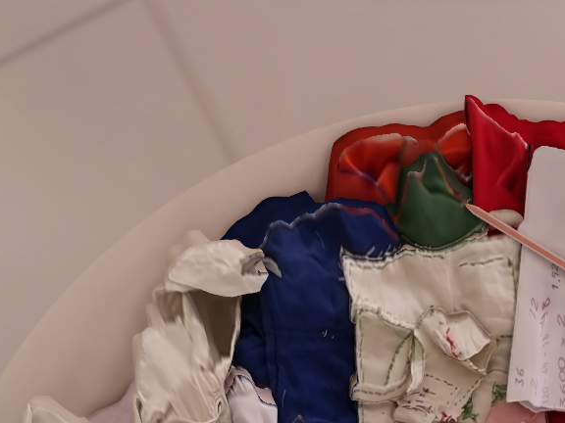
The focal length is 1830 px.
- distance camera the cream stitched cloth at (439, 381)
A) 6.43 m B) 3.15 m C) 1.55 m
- C
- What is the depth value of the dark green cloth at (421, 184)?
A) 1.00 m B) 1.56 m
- B
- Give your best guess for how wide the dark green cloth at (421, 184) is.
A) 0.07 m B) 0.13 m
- A
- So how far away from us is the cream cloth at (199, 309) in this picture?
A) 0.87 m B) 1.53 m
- B
